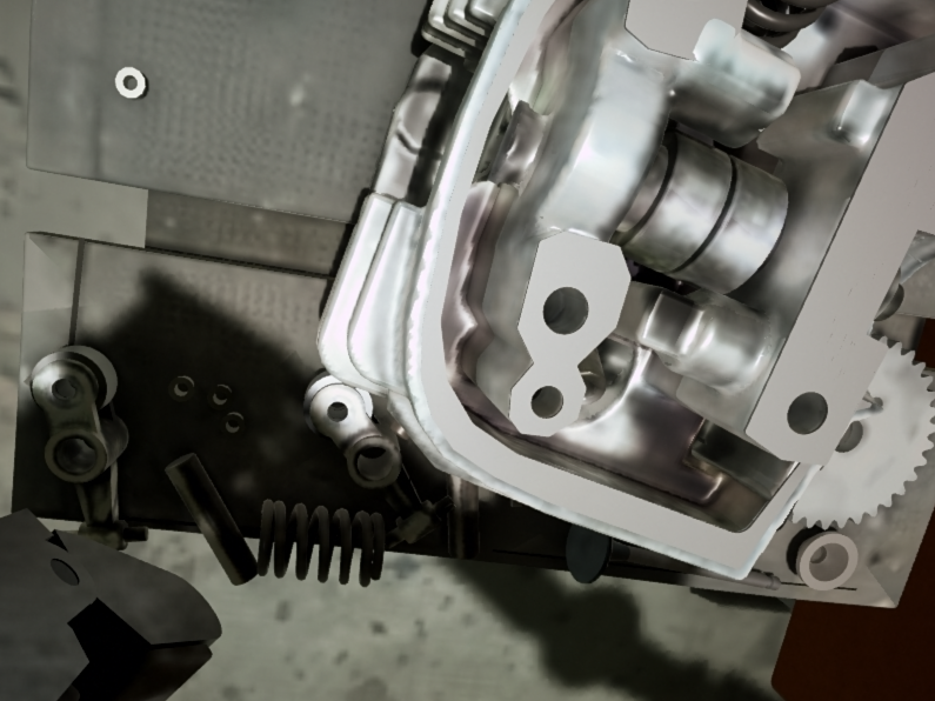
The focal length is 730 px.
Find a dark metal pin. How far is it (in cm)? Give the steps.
Pixel: (186, 480)
Edge pixels: (178, 458), (248, 580)
Span in pixels = √((248 - 178)² + (580 - 458)²) = 141 px
Actual span ≈ 4.4 cm
Depth = focal length × actual span / span in pixels = 730 × 4.4 / 141 = 22.8 cm
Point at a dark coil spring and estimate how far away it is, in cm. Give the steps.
Pixel: (276, 512)
Edge pixels: (259, 537), (384, 551)
Span in pixels = √((384 - 259)² + (551 - 537)²) = 126 px
Actual span ≈ 3.6 cm
Depth = focal length × actual span / span in pixels = 730 × 3.6 / 126 = 20.9 cm
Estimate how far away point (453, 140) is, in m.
0.14
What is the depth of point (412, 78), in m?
0.20
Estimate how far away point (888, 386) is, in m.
0.24
